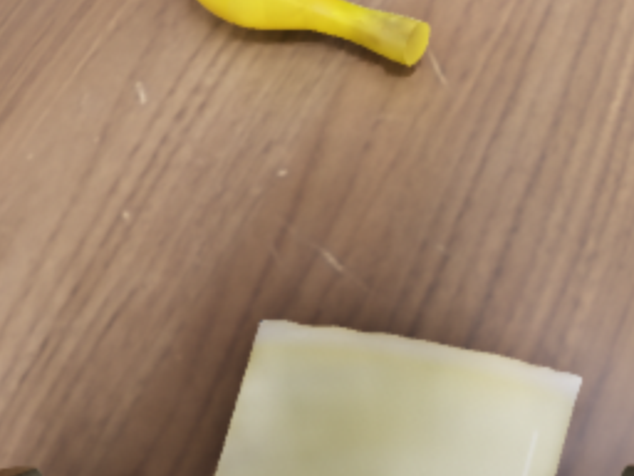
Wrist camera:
As for the pale yellow sponge near (395, 445) and the point at (238, 219), the farther away is the point at (238, 219).
As for the point at (110, 3) and the point at (110, 445), the farther away is the point at (110, 3).
As for the point at (598, 335) and the point at (434, 459), the farther away is the point at (598, 335).
The camera depth at the point at (261, 385) is 162mm.
The pale yellow sponge near (395, 445) and the point at (588, 268) sit about 72mm from each other.
The point at (588, 268) lies at roughly 187mm from the camera.
Going straight from the point at (434, 459) to the point at (598, 335) covers 57mm.
As the crow flies, the point at (110, 3) to the point at (110, 445) is 150mm.
